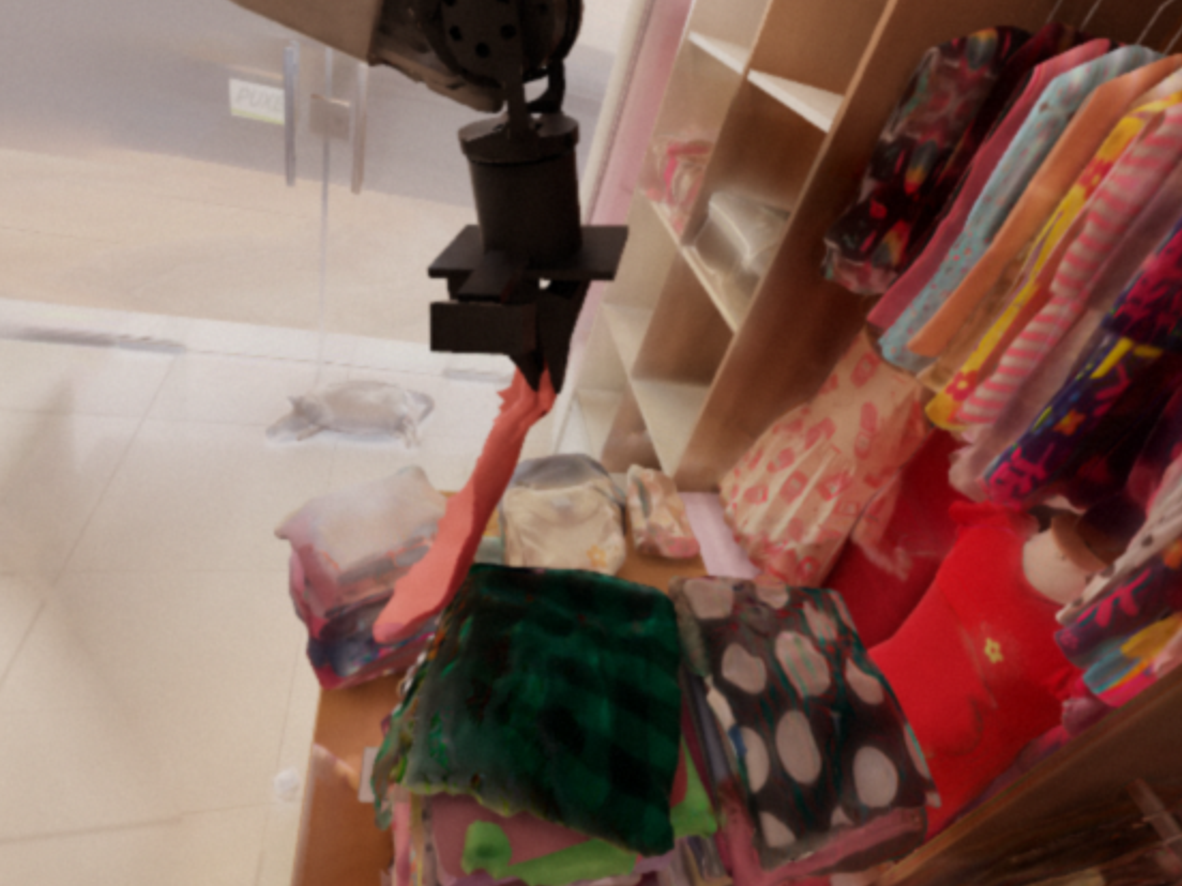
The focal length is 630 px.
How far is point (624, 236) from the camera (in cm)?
36.8
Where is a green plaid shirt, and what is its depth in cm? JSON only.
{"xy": [592, 647], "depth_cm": 50.7}
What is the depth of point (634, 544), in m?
1.055
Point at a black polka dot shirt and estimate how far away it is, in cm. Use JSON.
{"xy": [823, 681], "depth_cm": 56.4}
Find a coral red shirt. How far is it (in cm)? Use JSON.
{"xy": [489, 486], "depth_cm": 37.9}
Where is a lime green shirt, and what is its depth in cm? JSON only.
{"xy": [487, 844], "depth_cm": 40.7}
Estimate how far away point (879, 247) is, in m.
1.058
